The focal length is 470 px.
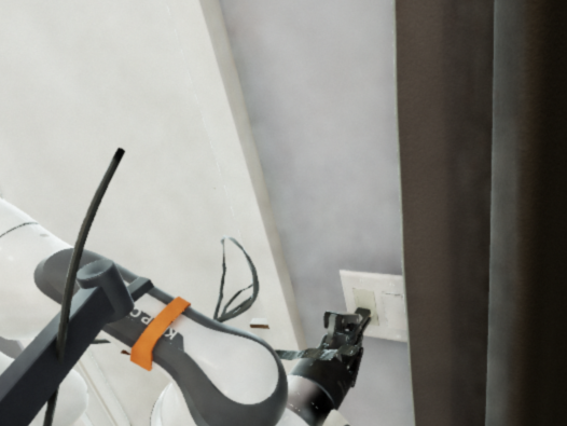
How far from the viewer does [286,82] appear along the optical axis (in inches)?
23.43

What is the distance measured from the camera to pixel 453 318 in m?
0.614

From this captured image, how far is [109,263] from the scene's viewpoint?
1.145ft

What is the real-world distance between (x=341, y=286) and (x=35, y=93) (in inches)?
30.75

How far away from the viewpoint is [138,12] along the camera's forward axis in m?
0.862

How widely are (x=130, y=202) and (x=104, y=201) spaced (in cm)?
7.6

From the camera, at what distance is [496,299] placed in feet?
1.372

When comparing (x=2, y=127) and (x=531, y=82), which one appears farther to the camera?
(x=2, y=127)

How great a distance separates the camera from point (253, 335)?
1.488 ft

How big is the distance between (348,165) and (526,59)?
1.027 feet

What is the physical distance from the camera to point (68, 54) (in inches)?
37.83

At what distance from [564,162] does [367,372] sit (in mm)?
516

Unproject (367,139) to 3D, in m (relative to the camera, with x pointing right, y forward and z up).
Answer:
(0.105, 0.575, 0.090)

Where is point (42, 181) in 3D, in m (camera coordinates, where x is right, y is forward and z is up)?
(-0.568, 1.169, 0.072)

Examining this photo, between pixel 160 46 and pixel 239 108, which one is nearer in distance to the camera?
pixel 239 108

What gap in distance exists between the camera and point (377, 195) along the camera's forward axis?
0.604 m

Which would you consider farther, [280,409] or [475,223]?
[475,223]
